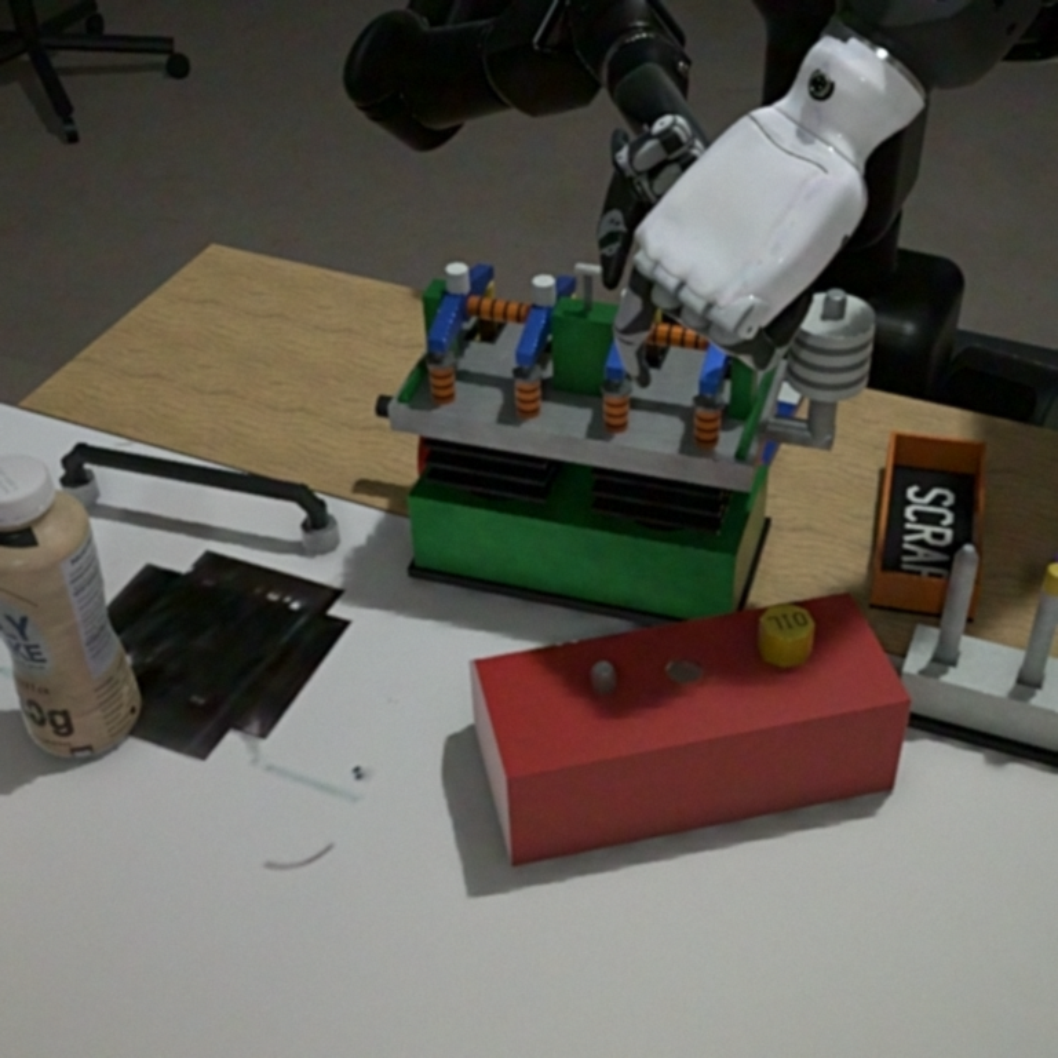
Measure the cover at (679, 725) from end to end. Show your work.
Real span: about 21.9 cm
Edges: (485, 764), (900, 681)
Span in pixels = sqrt((900 - 485)^2 + (764 - 681)^2) = 423 px
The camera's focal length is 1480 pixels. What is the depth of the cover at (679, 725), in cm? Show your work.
Distance from the camera = focal length * real span / span in pixels = 1480 * 21.9 / 423 = 76.6 cm
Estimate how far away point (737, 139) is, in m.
0.673
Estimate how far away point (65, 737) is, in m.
0.821
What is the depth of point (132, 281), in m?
2.713
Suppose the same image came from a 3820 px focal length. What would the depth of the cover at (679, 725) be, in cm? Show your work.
Distance from the camera = focal length * real span / span in pixels = 3820 * 21.9 / 423 = 197.8 cm
